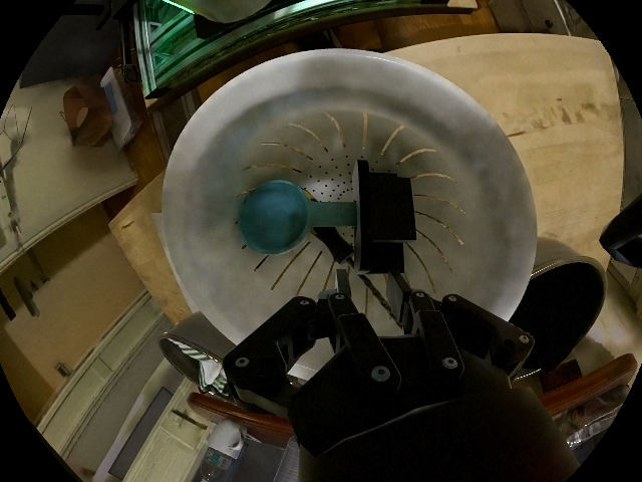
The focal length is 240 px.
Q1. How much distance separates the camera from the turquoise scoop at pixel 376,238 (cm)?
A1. About 17.5 cm.

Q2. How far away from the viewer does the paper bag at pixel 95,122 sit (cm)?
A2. The depth is 95.9 cm.

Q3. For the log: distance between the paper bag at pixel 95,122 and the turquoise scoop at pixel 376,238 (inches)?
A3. Best guess: 77.8 in.

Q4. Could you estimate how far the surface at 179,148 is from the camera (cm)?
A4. The camera is 11.6 cm from the surface at 179,148.

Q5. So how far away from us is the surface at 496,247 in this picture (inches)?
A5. Its depth is about 4.6 in.

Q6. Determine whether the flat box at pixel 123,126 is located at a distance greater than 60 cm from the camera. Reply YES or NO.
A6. YES.

